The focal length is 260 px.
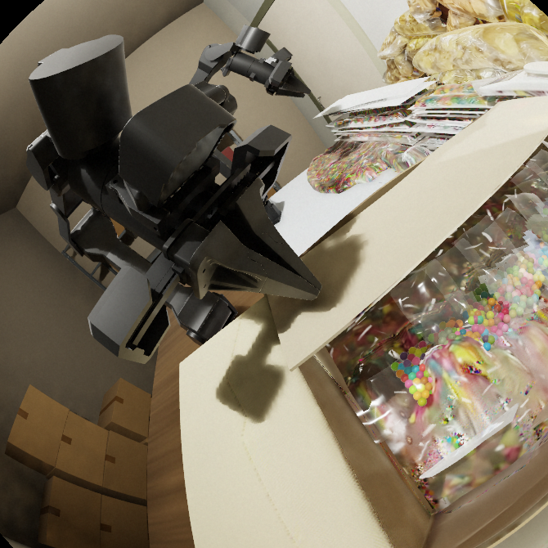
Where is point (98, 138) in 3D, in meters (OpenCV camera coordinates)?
(-0.102, -0.080, 0.113)

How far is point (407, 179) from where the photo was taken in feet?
0.73

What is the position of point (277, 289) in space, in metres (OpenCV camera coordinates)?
(0.002, 0.009, 0.161)

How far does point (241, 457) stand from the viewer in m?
0.14

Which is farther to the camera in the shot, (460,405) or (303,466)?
(460,405)

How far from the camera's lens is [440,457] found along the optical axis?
0.443 feet

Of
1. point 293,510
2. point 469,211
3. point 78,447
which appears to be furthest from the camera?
point 78,447

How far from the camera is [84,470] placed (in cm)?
96.2

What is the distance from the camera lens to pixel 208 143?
0.12 metres

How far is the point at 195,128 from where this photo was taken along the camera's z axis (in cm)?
9.4

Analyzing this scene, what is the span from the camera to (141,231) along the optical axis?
0.15 meters

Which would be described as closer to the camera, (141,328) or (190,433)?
(141,328)

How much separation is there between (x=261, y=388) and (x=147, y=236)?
0.419ft

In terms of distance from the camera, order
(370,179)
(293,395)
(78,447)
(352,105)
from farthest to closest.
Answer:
(78,447) → (352,105) → (370,179) → (293,395)

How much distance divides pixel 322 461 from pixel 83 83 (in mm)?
228

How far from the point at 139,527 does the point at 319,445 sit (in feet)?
6.22

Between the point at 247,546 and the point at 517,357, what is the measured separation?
0.23 metres

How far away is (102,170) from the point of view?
13.6 centimetres

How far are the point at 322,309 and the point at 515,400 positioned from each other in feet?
0.55

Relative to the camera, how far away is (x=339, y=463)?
10.4cm

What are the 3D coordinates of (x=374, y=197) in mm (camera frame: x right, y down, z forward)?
(103, -81, 249)

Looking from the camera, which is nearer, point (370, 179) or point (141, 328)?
point (141, 328)

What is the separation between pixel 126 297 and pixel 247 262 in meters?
0.07
